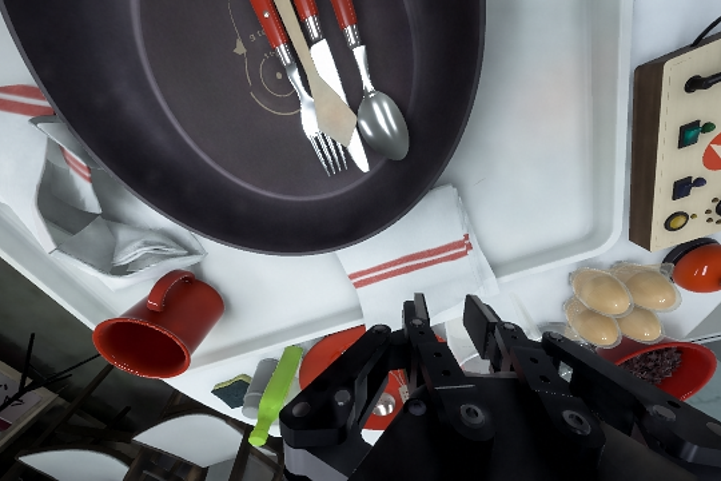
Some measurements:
Input: Gripper needs to go left or right to reach the red mug near (135,341)?
Output: left
Input: Can you tell how far the red mug near (135,341) is from the camera?
Output: about 29.1 cm
Input: Is the wooden utensil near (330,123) beyond where the jaws end up after a 13 cm advance along their pointing direction?
Output: no
Input: I'm aiming for the knife near (319,58): left or right from here?
Output: left
Input: I'm trying to aim at the spoon near (371,116) — tell me the sideways and up/down shift.
Output: left by 5.4 cm; up by 14.1 cm
Input: Is the dark frying pan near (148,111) less than 44 cm from where the fingers end?
Output: yes
Input: With respect to the gripper, is the wooden utensil located on the left or on the right?
Output: left
Input: Relative to my fingertips, how far to the side is pixel (274,287)?
Output: left by 18.9 cm
